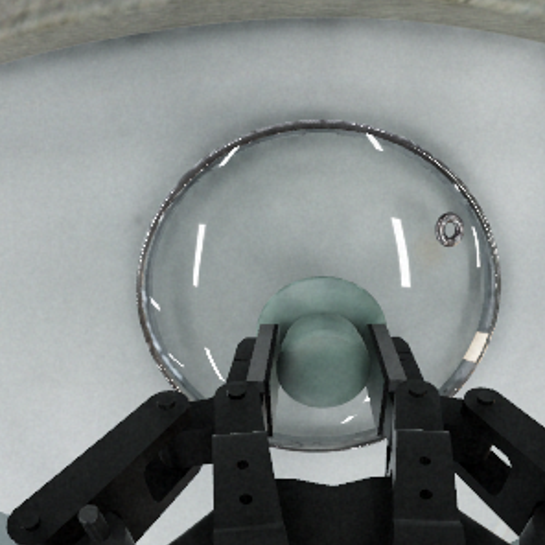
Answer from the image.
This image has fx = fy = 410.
Q: How far do you reckon the surface at (422, 387) is from the surface at (118, 286)? Answer in cm. Return JSON.
A: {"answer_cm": 14.4}
Q: If you measured from the camera, would the surface at (422, 387) or the surface at (118, 286) be closer? Return JSON.
A: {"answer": "surface at (422, 387)"}
Q: From this vantage point, how far off is the surface at (109, 15)? Answer in cm. Return JSON.
A: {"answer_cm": 10.7}
